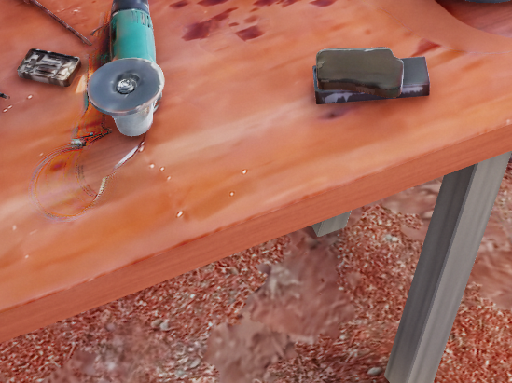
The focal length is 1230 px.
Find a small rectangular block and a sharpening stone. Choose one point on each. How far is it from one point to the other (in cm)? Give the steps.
Small rectangular block: at (61, 64), depth: about 175.2 cm
Sharpening stone: at (354, 73), depth: about 162.6 cm
Offset in the image plane: about 40.4 cm
Depth offset = 175.2 - 162.6 = 12.6 cm
Straight-line distance = sqrt(offset in the image plane^2 + depth offset^2) = sqrt(40.4^2 + 12.6^2) = 42.3 cm
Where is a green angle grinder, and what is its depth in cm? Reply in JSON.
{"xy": [123, 87], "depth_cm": 160.3}
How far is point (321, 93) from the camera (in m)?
1.64
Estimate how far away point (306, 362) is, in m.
2.24
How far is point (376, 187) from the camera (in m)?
1.59
